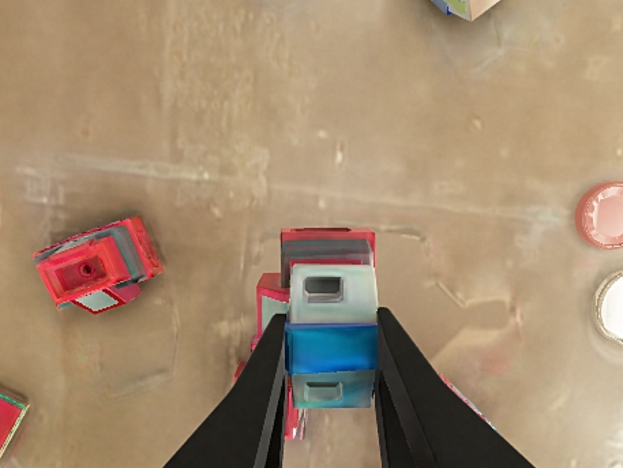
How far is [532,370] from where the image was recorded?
0.232 m

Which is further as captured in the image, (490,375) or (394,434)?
(490,375)

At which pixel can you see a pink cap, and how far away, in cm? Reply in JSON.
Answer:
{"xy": [597, 224], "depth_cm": 21.8}

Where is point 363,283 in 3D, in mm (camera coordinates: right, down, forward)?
(13, 12, 111)

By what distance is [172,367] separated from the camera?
0.232 meters

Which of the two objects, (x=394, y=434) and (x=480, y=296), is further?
(x=480, y=296)

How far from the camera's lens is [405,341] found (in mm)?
95

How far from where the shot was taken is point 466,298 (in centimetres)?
22.7

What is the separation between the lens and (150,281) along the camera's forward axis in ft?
0.741

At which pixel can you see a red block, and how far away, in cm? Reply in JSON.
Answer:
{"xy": [113, 254], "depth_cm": 19.7}

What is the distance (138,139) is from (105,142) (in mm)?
15

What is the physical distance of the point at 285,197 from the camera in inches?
8.69

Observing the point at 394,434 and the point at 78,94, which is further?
the point at 78,94

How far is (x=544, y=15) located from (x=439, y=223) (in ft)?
0.334

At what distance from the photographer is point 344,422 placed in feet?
0.773

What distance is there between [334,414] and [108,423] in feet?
0.389

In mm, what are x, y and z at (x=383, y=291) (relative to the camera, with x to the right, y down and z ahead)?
(36, 29, 227)

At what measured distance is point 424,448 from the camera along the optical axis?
2.69 inches

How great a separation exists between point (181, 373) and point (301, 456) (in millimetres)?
78
